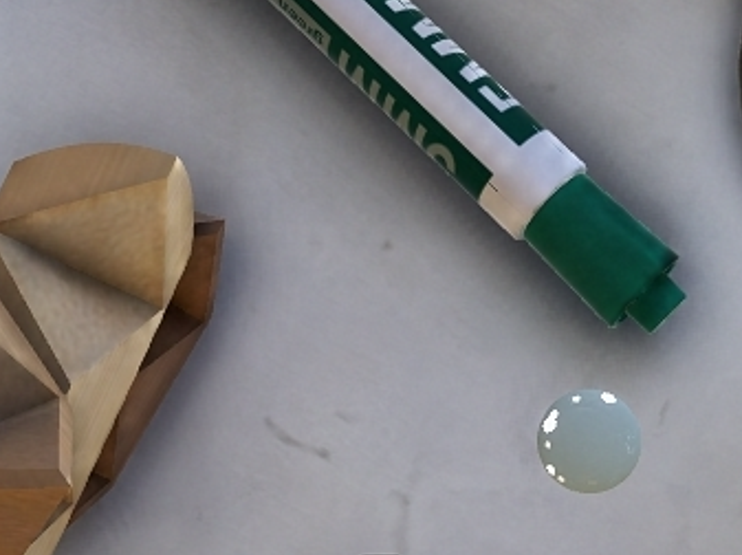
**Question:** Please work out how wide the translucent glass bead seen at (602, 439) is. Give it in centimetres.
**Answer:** about 1.8 centimetres

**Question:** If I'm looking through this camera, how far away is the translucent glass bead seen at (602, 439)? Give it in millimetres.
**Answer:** about 210 millimetres

